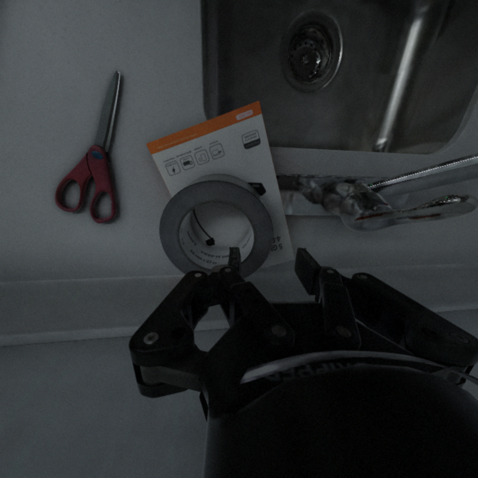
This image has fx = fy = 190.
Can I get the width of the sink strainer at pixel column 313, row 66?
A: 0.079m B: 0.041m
A
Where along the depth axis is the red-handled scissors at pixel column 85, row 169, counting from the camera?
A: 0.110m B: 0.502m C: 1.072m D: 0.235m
D
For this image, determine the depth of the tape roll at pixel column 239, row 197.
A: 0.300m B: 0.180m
B
